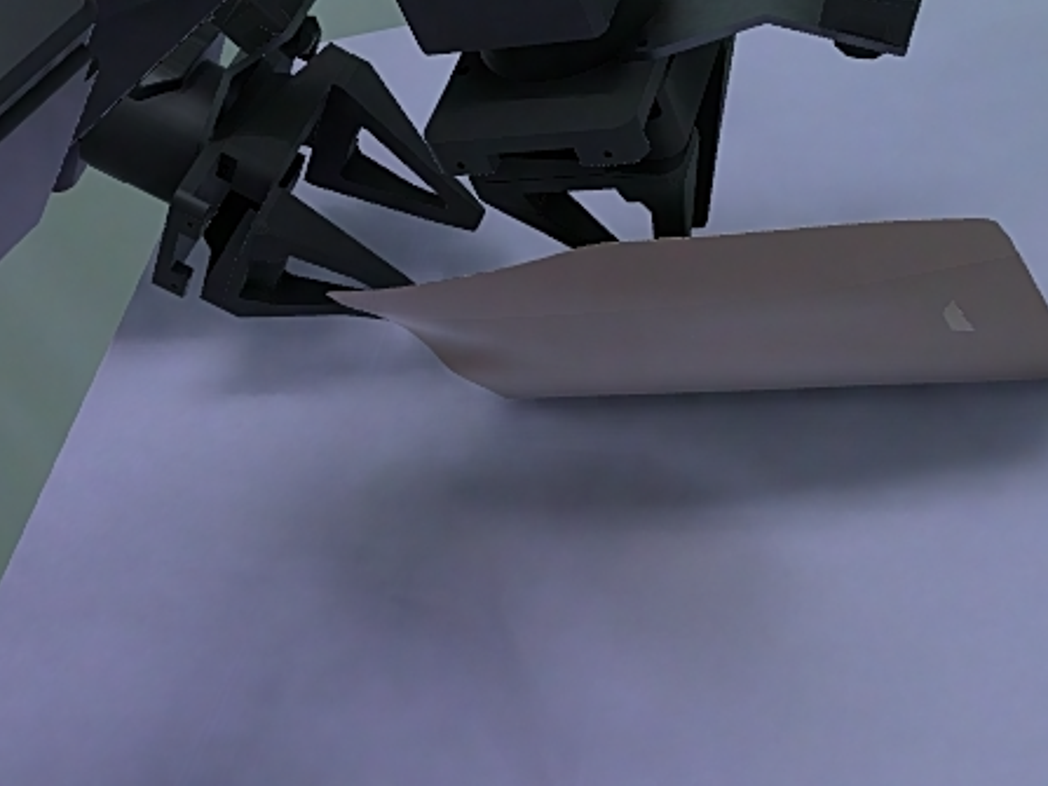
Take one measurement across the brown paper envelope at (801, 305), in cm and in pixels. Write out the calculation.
Actual size ≈ 20.6 cm
Endpoints: (394, 321), (1042, 296)
Size in the image = √((1042 − 394)² + (321 − 296)²) = 648 px
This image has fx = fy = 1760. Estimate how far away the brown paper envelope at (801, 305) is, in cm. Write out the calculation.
Depth = focal length × actual size ÷ size in the image = 1760 × 20.6 ÷ 648 = 56.0 cm
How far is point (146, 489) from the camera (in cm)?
70.5
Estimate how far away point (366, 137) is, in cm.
83.3
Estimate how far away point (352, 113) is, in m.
0.678
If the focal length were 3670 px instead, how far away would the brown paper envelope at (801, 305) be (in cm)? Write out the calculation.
Depth = focal length × actual size ÷ size in the image = 3670 × 20.6 ÷ 648 = 116.7 cm
